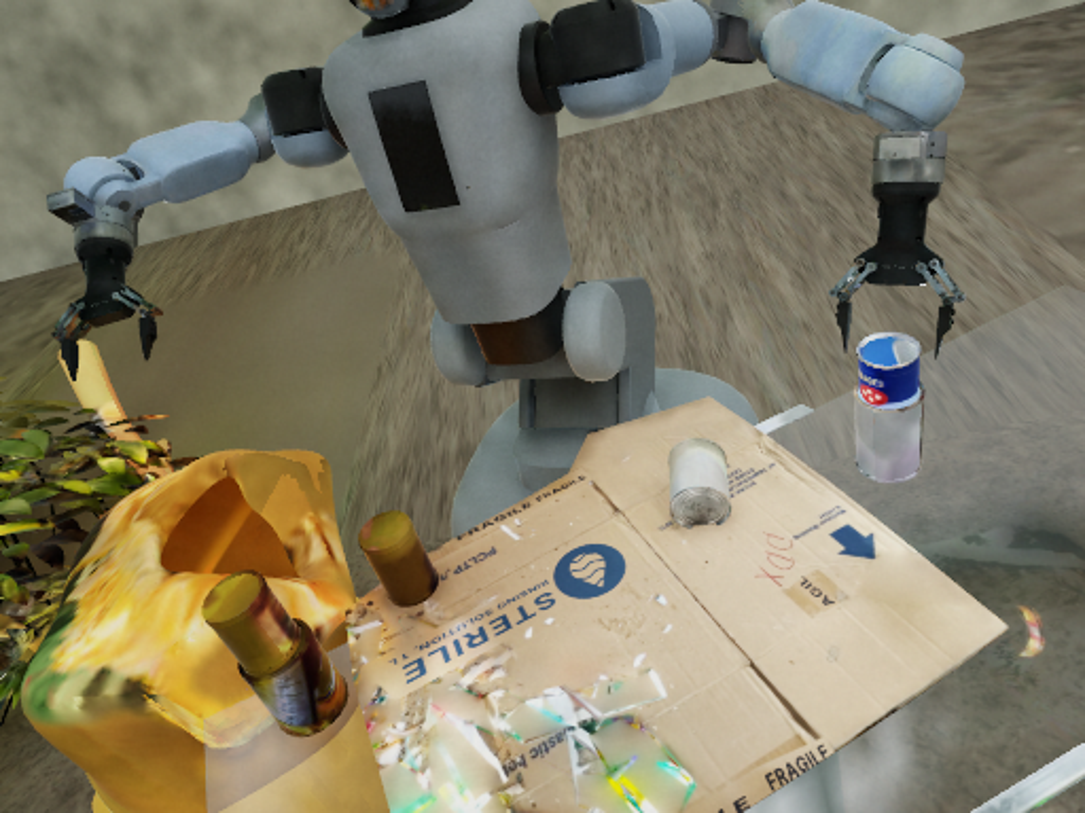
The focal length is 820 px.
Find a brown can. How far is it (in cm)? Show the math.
Location: (388, 532)
Edge pixels: (376, 514), (421, 603)
Apparent size = √((421 - 376)² + (603 - 514)²) = 100 px
Real size ≈ 12.6 cm
Depth = focal length × real size / apparent size = 820 × 12.6 / 100 = 103.3 cm
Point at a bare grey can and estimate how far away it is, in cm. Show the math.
Location: (700, 471)
Edge pixels: (697, 438), (701, 524)
Apparent size = √((701 - 697)² + (524 - 438)²) = 86 px
Real size ≈ 11.0 cm
Depth = focal length × real size / apparent size = 820 × 11.0 / 86 = 104.9 cm
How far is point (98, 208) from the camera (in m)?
1.138
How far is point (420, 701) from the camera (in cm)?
92.8
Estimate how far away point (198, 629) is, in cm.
95.5
